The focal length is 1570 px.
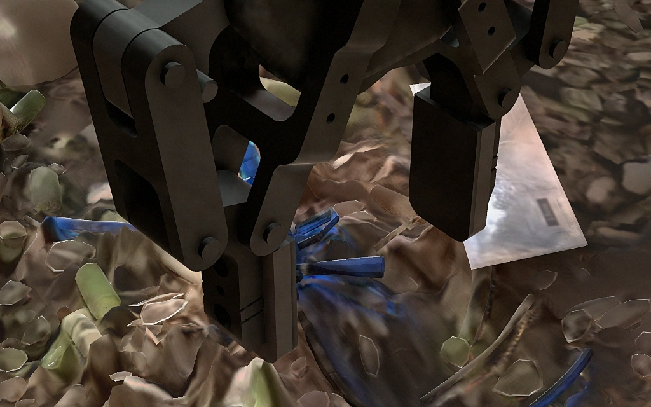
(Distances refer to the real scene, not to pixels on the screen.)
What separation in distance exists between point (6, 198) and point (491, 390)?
23.1cm

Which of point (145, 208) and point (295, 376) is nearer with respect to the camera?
point (145, 208)

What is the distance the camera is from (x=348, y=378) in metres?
0.589

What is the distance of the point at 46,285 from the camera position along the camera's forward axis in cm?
63.2

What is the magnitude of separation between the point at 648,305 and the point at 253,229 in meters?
0.358

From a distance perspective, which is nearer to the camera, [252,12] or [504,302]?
[252,12]

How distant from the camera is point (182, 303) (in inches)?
22.99

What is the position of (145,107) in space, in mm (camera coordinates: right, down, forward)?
(-34, -18, 299)

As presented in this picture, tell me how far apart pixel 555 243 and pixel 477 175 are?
24.7 centimetres

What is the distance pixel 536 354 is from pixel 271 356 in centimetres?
26.6

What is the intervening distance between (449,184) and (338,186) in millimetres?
257

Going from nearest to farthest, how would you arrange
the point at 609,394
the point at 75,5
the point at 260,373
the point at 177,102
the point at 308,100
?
the point at 177,102, the point at 308,100, the point at 260,373, the point at 609,394, the point at 75,5

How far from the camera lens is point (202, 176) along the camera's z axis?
1.045ft

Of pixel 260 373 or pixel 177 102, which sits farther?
pixel 260 373

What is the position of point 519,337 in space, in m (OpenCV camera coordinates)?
(0.077, 0.053, 0.622)

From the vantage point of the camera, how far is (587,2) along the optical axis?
85.0cm

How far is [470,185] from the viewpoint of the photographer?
0.396m

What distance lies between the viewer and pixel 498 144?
402mm

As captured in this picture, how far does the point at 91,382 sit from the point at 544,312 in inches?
7.22

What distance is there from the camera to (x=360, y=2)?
316mm

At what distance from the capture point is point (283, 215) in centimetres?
34.4

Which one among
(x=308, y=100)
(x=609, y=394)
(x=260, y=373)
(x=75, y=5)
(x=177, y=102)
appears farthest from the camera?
(x=75, y=5)

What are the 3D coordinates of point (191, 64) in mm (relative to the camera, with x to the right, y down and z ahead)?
(-26, -27, 300)
